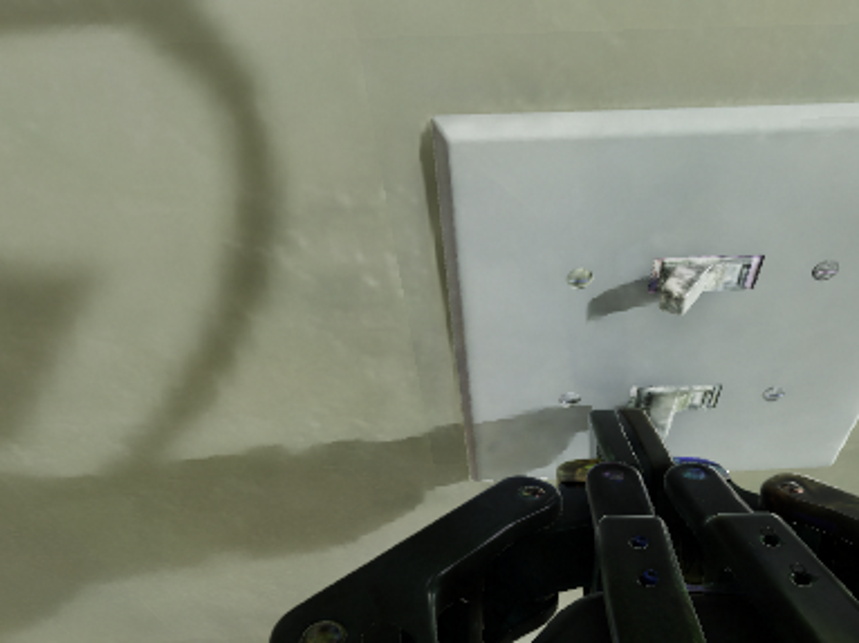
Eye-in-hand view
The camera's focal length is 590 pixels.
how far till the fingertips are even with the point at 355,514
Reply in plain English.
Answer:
In the gripper's forward direction, the gap from the tips to the point at 355,514 measures 3.7 cm.
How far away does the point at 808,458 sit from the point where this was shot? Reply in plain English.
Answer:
From the lens, the point at 808,458 is about 19.6 cm away.
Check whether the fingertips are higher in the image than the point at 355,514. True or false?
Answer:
True.
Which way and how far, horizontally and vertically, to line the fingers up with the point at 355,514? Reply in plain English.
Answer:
The planar move that aligns the end effector with the point at 355,514 is 8.7 cm to the left and 4.6 cm down.
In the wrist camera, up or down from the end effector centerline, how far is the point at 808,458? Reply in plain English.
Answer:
In the wrist view, the vertical jog that puts the tool tip in line with the point at 808,458 is 1.7 cm down.
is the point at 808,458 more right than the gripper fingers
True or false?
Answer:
True
